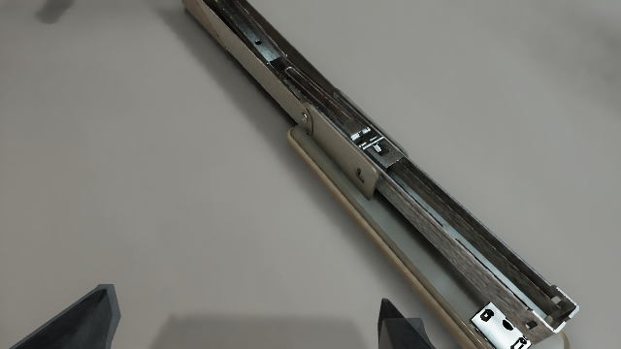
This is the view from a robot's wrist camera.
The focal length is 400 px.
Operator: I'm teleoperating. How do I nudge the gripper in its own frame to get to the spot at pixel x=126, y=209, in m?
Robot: You'd move 0.070 metres left, 0.024 metres down and 0.087 metres forward.
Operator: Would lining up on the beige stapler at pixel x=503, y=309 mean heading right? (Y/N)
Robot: Y.
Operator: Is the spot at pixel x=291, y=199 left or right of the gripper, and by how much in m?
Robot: 0.009 metres right, approximately.
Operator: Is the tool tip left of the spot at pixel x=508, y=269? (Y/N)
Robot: Y.
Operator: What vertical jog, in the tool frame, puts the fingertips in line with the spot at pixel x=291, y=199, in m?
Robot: Shift 0.023 metres down.
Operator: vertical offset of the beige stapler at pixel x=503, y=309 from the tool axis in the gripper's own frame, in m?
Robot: Go 0.033 metres down.
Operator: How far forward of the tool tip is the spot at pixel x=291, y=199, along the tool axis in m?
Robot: The spot at pixel x=291, y=199 is 0.095 metres ahead.
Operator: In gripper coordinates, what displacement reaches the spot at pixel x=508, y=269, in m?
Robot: The fingertips will meet the spot at pixel x=508, y=269 after a gripper-frame move of 0.094 metres right, 0.024 metres down and 0.042 metres forward.
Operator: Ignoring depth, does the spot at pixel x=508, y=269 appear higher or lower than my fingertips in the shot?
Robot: The spot at pixel x=508, y=269 is higher in the shot.
